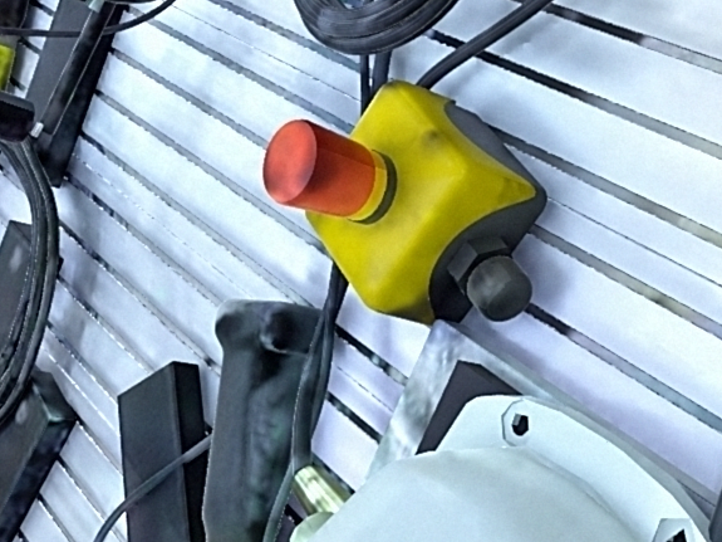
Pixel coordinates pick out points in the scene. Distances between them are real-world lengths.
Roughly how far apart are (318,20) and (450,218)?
148mm

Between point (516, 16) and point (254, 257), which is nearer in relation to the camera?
point (516, 16)

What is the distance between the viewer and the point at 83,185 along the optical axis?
0.824m

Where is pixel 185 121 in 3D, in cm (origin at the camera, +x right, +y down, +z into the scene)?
(-10.6, -9.0, 74.3)

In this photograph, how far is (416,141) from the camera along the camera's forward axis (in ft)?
1.639

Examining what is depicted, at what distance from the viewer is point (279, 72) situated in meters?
0.680

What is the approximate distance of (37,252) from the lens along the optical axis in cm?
77.6

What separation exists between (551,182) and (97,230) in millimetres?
375

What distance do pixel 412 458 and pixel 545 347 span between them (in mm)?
95

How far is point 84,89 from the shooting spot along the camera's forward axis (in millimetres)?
827

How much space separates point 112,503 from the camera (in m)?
0.723

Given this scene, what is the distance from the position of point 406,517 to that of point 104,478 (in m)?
0.371

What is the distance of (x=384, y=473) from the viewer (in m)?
0.429

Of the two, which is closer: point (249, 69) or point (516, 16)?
point (516, 16)

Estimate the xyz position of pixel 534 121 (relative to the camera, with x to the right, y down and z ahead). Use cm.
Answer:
(7.6, -6.5, 53.2)

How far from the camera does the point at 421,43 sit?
1.956 ft
